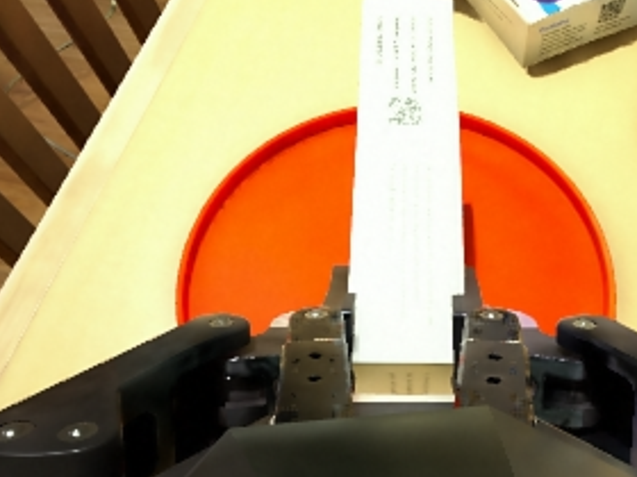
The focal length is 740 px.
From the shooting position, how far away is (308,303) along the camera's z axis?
0.27m

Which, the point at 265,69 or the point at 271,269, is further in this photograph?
the point at 265,69

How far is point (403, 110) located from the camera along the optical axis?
0.21 metres

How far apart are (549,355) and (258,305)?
14.4cm

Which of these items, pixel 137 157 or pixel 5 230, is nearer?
pixel 137 157

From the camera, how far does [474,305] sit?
0.556ft

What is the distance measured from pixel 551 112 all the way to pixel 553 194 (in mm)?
45

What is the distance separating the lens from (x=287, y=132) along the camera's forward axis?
30.6cm

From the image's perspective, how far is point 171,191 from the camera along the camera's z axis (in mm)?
309

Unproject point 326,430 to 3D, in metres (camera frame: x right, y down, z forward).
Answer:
(0.001, 0.018, 0.072)

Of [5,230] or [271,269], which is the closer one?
[271,269]

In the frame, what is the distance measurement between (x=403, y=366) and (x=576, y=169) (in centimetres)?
16.1

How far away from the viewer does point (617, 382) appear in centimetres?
14.9

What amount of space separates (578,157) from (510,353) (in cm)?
19.3

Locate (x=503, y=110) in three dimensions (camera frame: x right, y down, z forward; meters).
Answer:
(0.081, -0.056, 0.314)

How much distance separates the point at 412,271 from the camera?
182mm

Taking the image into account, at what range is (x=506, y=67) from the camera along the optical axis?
12.85 inches
